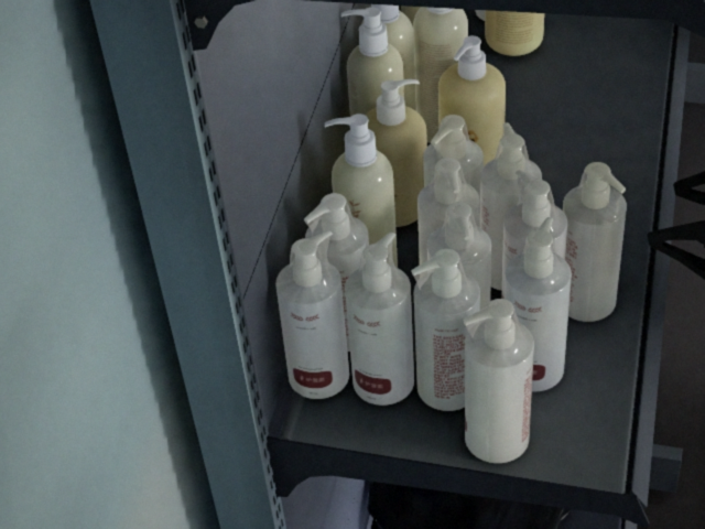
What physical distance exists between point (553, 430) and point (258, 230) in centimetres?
33.2

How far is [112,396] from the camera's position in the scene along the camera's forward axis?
1136 millimetres

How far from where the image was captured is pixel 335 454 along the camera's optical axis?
4.156 ft

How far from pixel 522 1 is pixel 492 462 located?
502mm

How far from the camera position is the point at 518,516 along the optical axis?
171.3 centimetres

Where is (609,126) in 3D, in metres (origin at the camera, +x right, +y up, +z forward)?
(0.296, 0.159, 1.572)

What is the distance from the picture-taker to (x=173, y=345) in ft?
4.184

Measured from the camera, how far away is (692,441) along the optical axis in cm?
267.2

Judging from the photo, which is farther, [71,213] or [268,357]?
[268,357]

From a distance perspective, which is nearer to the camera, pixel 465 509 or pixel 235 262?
pixel 235 262

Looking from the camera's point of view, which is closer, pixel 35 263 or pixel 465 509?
pixel 35 263

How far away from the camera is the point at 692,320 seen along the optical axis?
289.9 cm

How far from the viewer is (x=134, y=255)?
1.151m

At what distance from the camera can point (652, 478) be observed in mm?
2574

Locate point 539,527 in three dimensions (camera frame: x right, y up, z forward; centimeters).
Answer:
(23.4, -33.0, 171.7)

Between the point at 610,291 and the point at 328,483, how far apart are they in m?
0.435

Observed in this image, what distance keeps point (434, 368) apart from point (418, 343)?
0.091ft
